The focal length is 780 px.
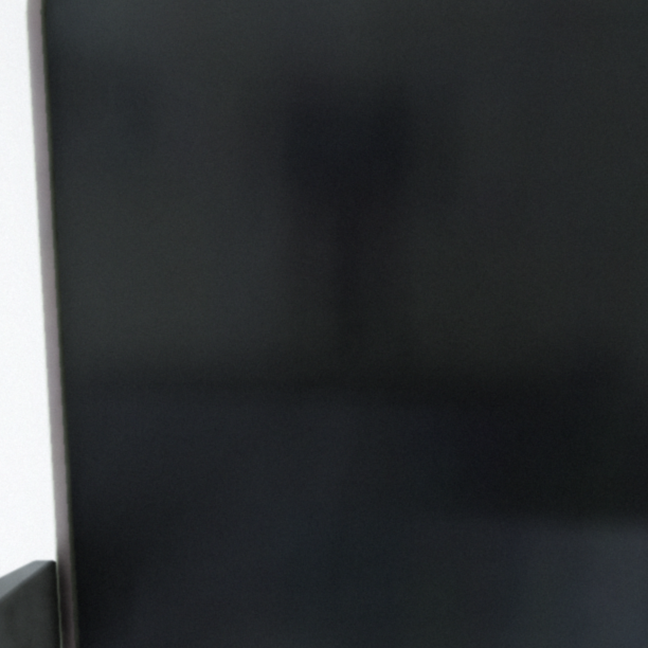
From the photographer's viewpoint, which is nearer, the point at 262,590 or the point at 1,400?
the point at 262,590

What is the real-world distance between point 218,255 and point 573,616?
63 mm

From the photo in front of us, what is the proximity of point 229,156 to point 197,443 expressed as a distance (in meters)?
0.034

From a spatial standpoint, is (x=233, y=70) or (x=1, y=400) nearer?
(x=233, y=70)

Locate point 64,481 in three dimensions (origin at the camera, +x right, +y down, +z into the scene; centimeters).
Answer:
(-3.2, 1.9, 9.5)

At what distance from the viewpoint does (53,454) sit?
3.73 inches

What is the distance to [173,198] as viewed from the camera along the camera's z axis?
0.091m

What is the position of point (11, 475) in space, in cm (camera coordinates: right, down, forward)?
(-5.9, 2.9, 14.8)

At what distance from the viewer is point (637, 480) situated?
0.095 m

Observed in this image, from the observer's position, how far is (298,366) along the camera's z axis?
9.4 centimetres

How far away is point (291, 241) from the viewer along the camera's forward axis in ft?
0.300

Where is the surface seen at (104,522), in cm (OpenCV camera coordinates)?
(-2.7, 2.4, 9.6)

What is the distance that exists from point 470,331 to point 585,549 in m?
0.031

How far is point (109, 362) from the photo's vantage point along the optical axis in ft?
0.307

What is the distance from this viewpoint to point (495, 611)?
98 mm

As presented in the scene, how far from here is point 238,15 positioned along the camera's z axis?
8.8 cm

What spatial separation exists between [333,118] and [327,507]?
47 mm

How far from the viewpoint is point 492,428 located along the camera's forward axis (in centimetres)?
9.4

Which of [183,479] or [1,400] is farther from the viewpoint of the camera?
[1,400]

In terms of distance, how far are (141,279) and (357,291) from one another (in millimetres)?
26

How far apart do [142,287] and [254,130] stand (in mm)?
23
